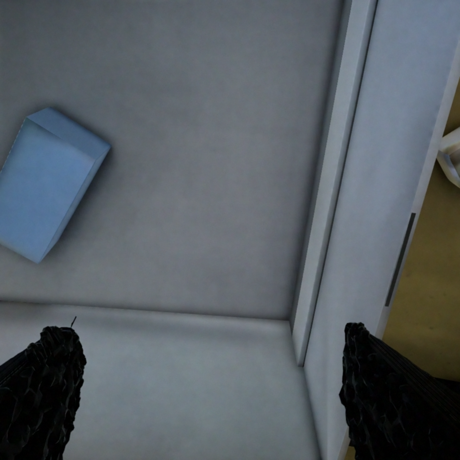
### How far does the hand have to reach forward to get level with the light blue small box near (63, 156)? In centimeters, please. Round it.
That'd be 10 cm.

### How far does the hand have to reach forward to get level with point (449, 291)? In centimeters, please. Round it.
That'd be 16 cm.

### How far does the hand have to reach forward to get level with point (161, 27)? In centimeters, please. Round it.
That'd be 13 cm.

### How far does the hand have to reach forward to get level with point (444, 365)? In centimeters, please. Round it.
That'd be 16 cm.

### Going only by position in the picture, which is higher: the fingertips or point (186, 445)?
The fingertips are higher in the picture.

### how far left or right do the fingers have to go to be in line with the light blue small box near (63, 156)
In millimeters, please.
66 mm to the left, more or less.

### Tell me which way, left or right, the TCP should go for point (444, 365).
Hmm, right.

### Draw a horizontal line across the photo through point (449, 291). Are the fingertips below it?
Yes.

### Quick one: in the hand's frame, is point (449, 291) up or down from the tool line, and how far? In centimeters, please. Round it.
You'd move 11 cm down.

